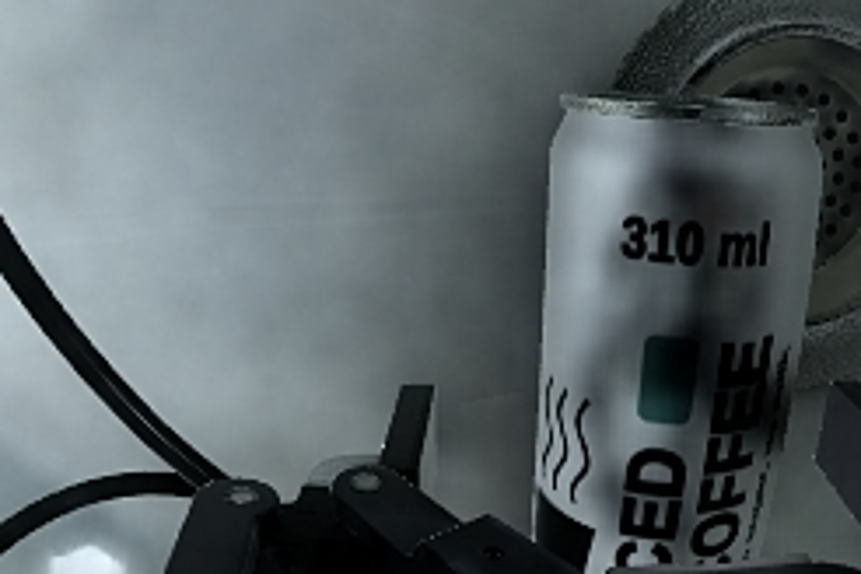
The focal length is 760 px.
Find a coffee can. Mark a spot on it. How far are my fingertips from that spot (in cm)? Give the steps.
Where the fingertips would meet: at (621, 403), depth ≈ 17.0 cm
Coffee can: at (652, 306), depth ≈ 13.5 cm
Forward = object depth - fingertip depth = 13.5 - 17.0 = -3.5 cm
Right of the fingertips ≈ -0.1 cm
Down from the fingertips ≈ -2.5 cm
Distance = √(forward² + right² + down²) = √((-3.5)² + (-0.1)² + (-2.5)²) = 4.3 cm
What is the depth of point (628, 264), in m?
0.14
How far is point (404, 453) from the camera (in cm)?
12.5
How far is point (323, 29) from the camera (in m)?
0.17
